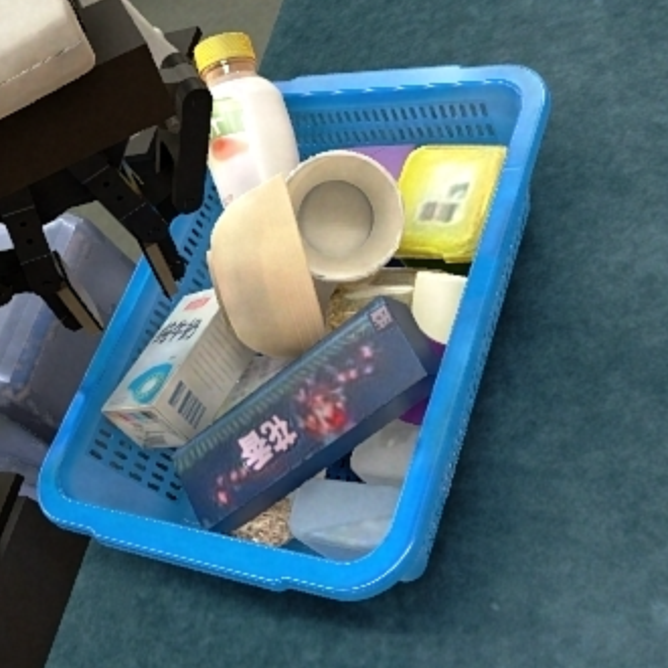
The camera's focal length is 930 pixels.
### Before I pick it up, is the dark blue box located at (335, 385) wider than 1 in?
Yes.

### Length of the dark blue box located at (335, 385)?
6.8 in.

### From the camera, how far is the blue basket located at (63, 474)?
22.9 in.

